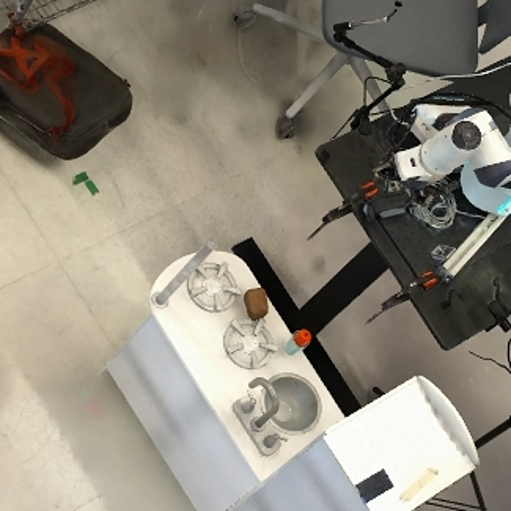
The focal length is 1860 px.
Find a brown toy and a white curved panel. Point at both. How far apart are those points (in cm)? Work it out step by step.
Brown toy: pixel (253, 312), depth ≈ 460.3 cm
White curved panel: pixel (445, 404), depth ≈ 431.0 cm
Gap across the image ≈ 51.5 cm
Depth gap = 460.3 − 431.0 = 29.3 cm
Total distance = √(gap across the image² + depth gap²) = √(51.5² + 29.3²) = 59.3 cm
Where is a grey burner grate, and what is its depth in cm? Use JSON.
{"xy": [216, 294], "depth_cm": 461.2}
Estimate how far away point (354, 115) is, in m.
4.704
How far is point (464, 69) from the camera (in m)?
5.263
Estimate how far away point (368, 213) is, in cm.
452.2
